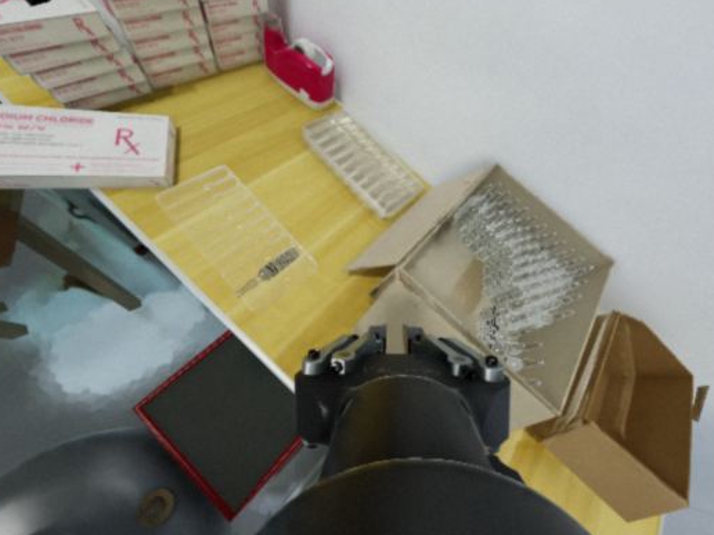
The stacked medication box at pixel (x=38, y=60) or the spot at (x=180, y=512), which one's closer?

The stacked medication box at pixel (x=38, y=60), by the look of it.

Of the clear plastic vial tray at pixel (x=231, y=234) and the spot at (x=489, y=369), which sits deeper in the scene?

It would be the clear plastic vial tray at pixel (x=231, y=234).

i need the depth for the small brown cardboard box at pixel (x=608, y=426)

Maybe 35.4 cm.

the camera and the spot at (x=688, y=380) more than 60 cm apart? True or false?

False.

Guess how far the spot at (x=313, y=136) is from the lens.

The depth is 43.8 cm.

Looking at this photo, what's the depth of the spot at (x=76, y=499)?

Depth: 61.3 cm.

